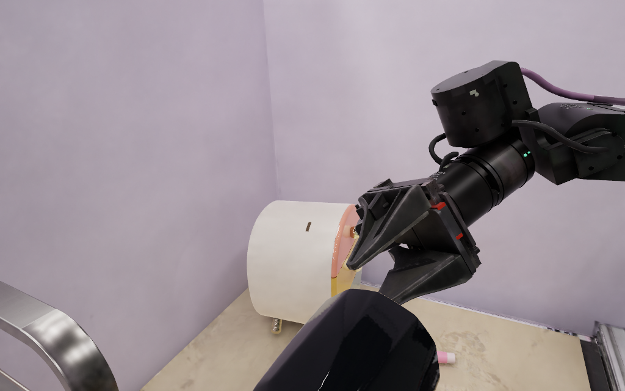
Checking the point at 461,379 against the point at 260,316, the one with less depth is the point at 461,379.
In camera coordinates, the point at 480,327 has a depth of 30.8 inches.
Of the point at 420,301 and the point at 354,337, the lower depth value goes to the point at 354,337.
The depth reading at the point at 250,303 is 34.8 inches.
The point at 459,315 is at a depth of 32.1 inches.
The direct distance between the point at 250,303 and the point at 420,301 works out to 15.4 inches.
